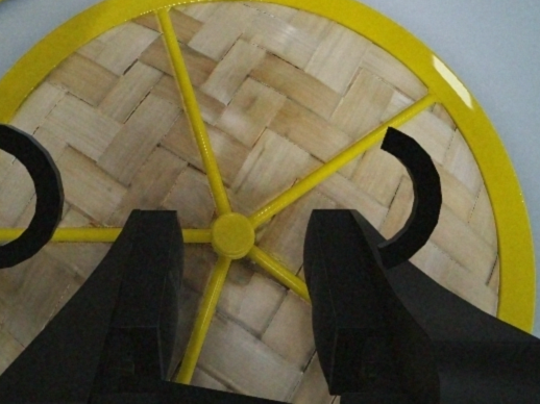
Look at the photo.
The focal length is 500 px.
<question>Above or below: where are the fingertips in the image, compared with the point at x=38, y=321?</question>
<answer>Above</answer>
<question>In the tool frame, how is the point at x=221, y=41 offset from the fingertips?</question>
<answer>7 mm left, 37 mm up, 72 mm forward</answer>
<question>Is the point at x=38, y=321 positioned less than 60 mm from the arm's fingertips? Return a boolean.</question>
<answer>False</answer>
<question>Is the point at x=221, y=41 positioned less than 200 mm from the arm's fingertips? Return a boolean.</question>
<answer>True</answer>
